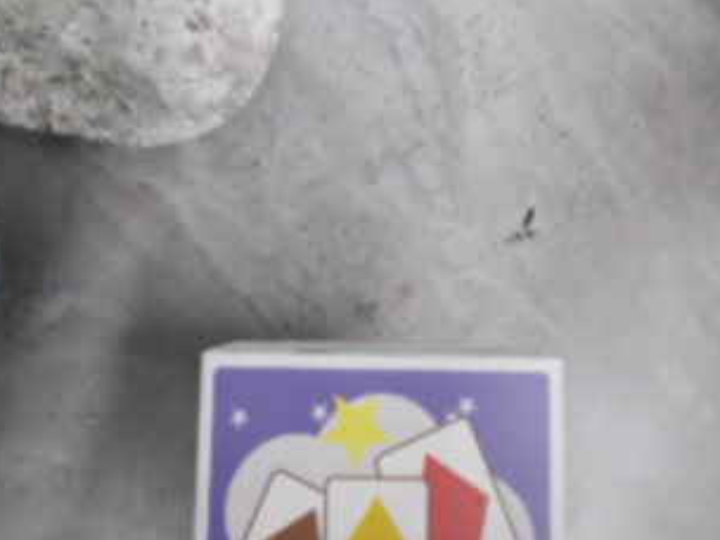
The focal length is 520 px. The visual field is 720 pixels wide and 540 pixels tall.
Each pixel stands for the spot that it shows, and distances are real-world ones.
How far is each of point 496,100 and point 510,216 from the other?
0.04m

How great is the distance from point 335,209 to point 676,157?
0.11 metres

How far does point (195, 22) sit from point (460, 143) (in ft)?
0.27

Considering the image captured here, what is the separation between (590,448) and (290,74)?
0.476ft

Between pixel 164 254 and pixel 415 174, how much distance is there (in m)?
0.08

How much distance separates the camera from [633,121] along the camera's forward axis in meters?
0.16

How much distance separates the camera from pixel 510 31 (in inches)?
6.29

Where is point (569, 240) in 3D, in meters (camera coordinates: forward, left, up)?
(0.156, -0.064, 0.009)

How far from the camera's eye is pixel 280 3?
125 mm

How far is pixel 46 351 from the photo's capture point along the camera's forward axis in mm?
160

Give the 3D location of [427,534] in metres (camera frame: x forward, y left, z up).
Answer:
(0.077, -0.010, -0.039)

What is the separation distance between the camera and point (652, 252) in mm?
155

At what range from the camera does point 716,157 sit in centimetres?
15.5

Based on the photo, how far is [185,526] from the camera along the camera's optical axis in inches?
6.15

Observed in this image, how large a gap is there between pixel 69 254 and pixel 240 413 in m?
0.11

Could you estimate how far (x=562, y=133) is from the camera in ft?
0.52

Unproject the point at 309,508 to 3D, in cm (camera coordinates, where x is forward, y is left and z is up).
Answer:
(7.8, 0.7, -3.5)

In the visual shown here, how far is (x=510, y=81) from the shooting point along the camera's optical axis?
0.522ft
